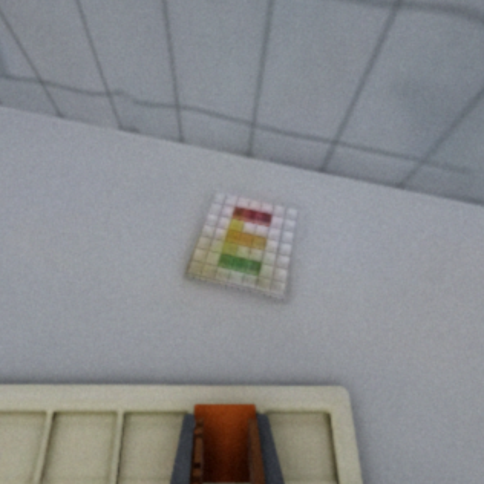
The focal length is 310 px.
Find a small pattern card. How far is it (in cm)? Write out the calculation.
Pixel: (241, 238)
Endpoints: (199, 232), (292, 254)
Size in pixels = √((292 − 199)² + (254 − 232)²) = 96 px
Actual size ≈ 5.0 cm
Depth = focal length × actual size / size in pixels = 310 × 5.0 / 96 = 16.1 cm
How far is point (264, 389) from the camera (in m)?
0.132
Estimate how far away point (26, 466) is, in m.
0.123
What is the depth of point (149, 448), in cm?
12.5
